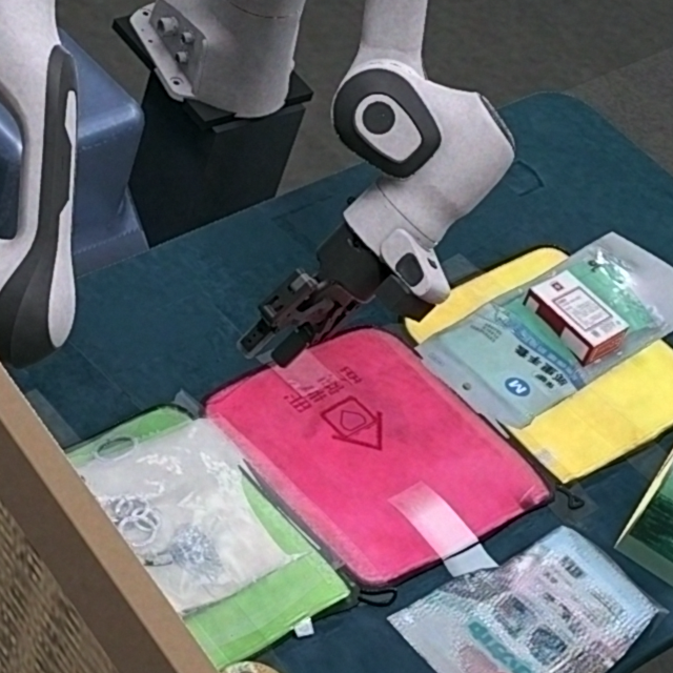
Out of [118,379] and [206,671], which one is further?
[118,379]

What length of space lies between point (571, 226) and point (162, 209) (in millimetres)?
515

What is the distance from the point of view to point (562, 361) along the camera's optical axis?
2.407m

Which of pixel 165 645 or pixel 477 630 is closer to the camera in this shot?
pixel 165 645

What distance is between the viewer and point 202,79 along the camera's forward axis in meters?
2.543

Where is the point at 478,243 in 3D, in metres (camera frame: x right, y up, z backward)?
(0.170, 0.111, -2.539)

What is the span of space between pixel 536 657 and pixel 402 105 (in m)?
0.558

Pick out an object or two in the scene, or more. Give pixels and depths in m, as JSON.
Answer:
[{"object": "flat plastic packet", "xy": [537, 365], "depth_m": 2.392}, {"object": "yellow cloth", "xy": [639, 415], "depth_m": 2.401}]

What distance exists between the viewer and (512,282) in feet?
8.207

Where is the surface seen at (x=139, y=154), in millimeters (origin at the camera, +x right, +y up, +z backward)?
(-251, 232, -2694)

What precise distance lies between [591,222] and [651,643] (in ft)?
2.123

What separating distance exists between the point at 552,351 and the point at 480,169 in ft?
1.327

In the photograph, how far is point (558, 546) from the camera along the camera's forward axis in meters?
2.192

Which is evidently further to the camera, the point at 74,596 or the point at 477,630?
the point at 477,630

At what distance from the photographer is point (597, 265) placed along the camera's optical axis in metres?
2.554

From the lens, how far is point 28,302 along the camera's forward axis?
5.460ft

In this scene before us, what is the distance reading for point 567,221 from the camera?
2.617 metres

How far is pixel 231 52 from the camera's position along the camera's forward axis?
2519 millimetres
